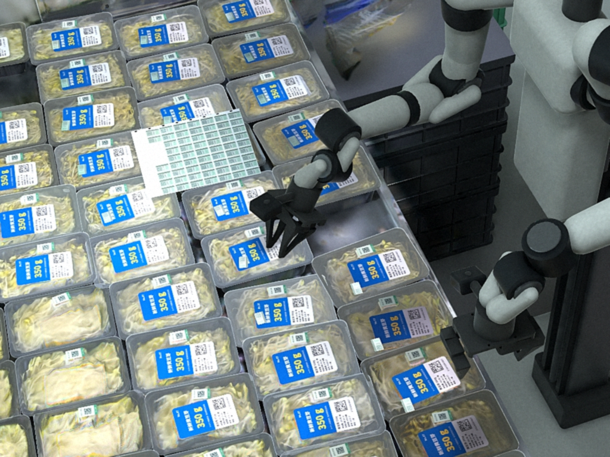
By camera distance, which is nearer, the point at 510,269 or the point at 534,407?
the point at 510,269

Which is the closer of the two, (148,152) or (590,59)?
(590,59)

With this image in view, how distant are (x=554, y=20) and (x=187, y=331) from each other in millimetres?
806

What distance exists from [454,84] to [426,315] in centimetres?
41.9

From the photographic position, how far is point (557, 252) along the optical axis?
1.739m

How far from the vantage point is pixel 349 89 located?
290.2 cm

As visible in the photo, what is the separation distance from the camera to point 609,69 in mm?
1855

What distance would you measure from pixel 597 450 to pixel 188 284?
1047 mm

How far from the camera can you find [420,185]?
3193 millimetres

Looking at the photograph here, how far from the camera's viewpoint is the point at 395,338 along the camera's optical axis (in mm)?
2254

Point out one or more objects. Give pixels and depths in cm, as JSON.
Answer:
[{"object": "sprout box", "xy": [63, 428], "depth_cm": 216.7}]

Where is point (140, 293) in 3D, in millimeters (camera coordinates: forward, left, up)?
(2337, 288, -115)

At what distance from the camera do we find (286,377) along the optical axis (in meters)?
2.216

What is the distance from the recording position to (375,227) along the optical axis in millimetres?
2486

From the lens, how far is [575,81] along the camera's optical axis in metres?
2.009

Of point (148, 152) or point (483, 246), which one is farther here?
point (483, 246)

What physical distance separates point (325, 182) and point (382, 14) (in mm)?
906

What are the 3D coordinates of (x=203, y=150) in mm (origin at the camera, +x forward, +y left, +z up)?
(2549, 195, 149)
